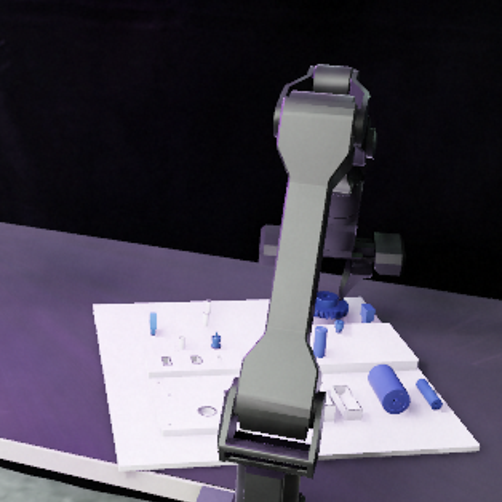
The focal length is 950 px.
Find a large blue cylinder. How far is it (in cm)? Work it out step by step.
Position in the image: (390, 387)
Opposite edges: (375, 366), (402, 412)
Size in the image = sqrt((402 - 375)**2 + (412 - 366)**2) = 53 px
Real size ~ 6.4 cm
Depth = focal length * real size / size in the image = 950 * 6.4 / 53 = 114.7 cm
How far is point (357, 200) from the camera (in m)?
1.174
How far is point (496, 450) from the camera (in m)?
1.016
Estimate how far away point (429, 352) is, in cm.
122.5
